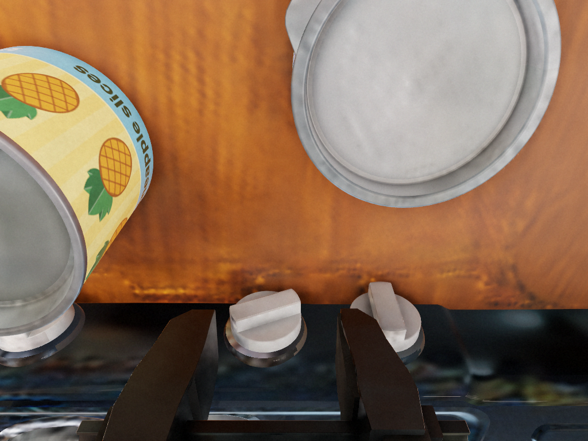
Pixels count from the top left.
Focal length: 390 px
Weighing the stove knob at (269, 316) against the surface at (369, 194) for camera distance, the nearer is the surface at (369, 194).
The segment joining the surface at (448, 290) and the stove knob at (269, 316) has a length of 8 centimeters.
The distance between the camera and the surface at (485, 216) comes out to 15 centimeters.
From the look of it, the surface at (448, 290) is 17 centimeters from the camera.
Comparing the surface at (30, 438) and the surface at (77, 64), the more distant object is the surface at (30, 438).
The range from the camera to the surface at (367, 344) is 11 centimeters.
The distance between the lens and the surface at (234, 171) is 14 centimeters.
